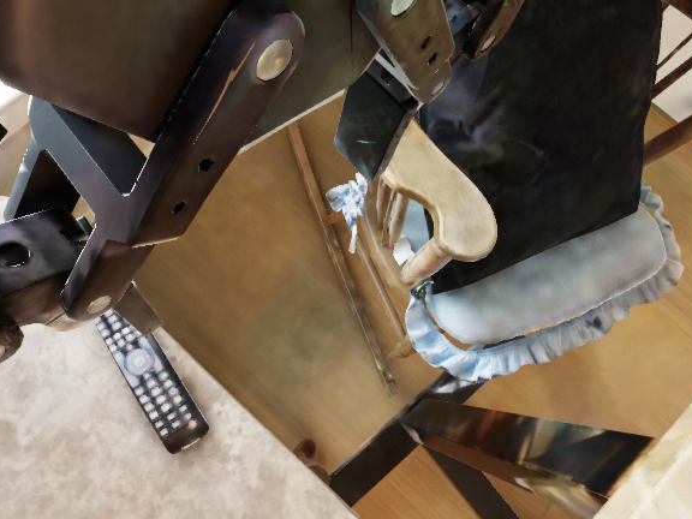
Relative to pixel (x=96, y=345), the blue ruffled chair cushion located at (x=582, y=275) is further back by 0.23 m.
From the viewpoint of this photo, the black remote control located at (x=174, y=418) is 0.43 m away.
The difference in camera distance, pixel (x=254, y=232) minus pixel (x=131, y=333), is 0.64 m.
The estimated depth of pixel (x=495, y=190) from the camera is 0.54 m.
